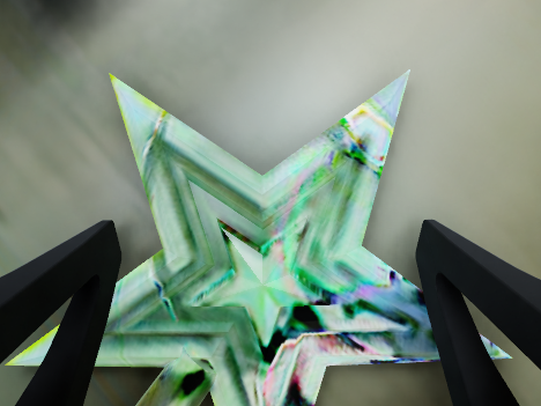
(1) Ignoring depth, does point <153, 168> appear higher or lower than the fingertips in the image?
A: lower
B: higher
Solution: B
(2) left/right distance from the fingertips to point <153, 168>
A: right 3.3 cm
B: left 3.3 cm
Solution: B
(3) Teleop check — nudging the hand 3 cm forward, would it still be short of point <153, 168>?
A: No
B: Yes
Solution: A
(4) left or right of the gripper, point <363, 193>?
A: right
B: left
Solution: A
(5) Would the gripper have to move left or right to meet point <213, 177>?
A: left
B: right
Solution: A
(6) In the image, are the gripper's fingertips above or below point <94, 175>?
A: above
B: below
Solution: B
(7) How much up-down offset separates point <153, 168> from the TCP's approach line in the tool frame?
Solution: Up 1.6 cm
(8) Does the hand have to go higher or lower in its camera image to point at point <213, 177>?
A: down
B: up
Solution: B
